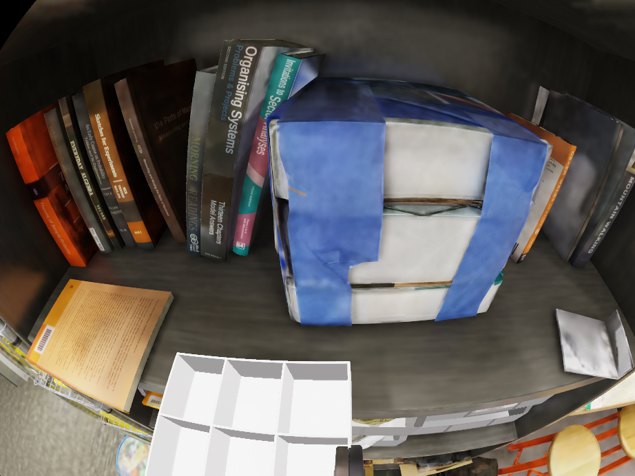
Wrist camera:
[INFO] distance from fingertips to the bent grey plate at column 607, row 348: 329 mm
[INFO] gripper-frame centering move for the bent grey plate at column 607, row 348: right: 313 mm; up: 11 mm
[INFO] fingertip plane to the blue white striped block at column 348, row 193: 37 mm
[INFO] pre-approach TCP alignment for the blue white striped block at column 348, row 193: left: 1 mm; up: 154 mm
